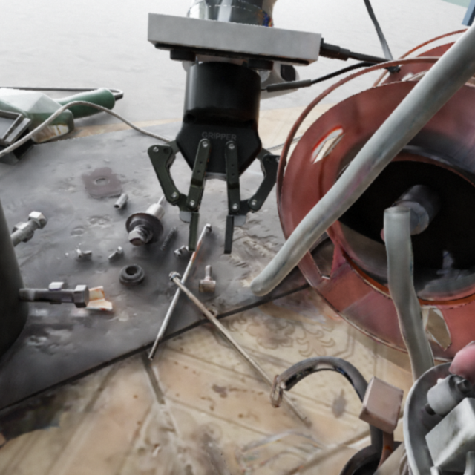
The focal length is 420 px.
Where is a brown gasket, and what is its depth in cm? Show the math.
Position in the image: (95, 190)
Edge pixels: (84, 186), (120, 178)
Size in pixels = √((120 − 84)² + (186 − 178)²) = 37 px
True size ≈ 4.7 cm
Depth = focal length × true size ÷ size in pixels = 420 × 4.7 ÷ 37 = 53.4 cm
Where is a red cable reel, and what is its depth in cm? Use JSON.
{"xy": [462, 145], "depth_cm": 25.3}
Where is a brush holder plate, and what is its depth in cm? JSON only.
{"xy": [460, 439], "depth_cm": 12.0}
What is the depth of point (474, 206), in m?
0.30
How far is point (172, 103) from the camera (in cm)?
79.7
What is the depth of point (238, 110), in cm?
38.0
